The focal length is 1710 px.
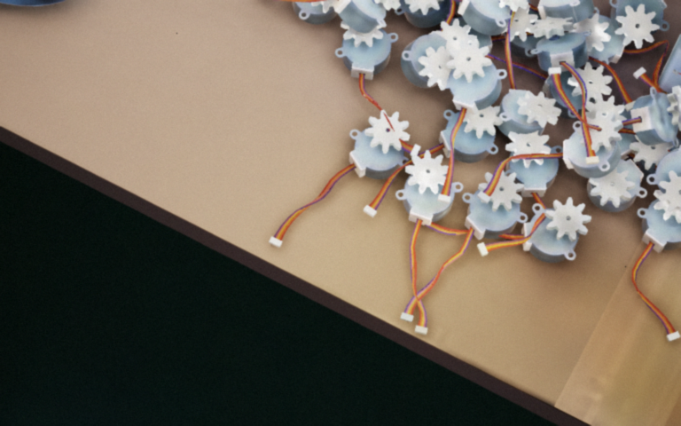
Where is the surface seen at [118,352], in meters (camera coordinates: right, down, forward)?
(-0.259, 0.163, 1.994)

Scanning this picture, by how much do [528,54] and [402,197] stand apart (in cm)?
15.4

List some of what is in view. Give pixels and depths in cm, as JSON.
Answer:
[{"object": "heaped motor", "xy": [558, 46], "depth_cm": 127.0}]

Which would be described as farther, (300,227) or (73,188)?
(73,188)

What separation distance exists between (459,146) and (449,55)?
0.07m

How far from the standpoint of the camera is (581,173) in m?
1.25

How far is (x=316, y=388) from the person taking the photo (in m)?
1.99

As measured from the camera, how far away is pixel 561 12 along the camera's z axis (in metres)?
1.28

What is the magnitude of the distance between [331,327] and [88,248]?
0.31 m

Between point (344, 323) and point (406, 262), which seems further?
point (344, 323)

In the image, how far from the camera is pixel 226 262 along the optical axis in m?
2.04

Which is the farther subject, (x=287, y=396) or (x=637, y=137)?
(x=287, y=396)

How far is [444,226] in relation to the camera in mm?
1261

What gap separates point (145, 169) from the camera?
126.8cm

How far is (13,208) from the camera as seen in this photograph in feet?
6.75

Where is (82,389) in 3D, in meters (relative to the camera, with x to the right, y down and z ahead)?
(-0.298, 0.204, 1.976)

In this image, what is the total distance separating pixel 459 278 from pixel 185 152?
22.5 cm

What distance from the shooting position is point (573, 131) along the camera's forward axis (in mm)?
1294
